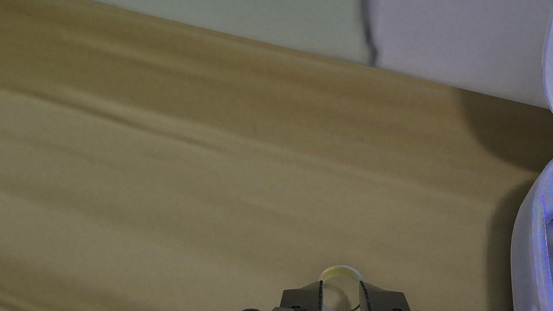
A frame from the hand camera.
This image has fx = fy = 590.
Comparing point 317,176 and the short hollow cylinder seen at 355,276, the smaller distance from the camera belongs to the short hollow cylinder seen at 355,276.
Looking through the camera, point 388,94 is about 312 millimeters away.
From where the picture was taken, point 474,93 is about 309 millimeters away.
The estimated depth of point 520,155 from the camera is 290 millimeters.
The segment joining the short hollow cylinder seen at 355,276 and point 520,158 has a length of 111 millimeters.
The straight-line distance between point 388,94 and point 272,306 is 126 millimeters.
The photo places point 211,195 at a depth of 291 millimeters.
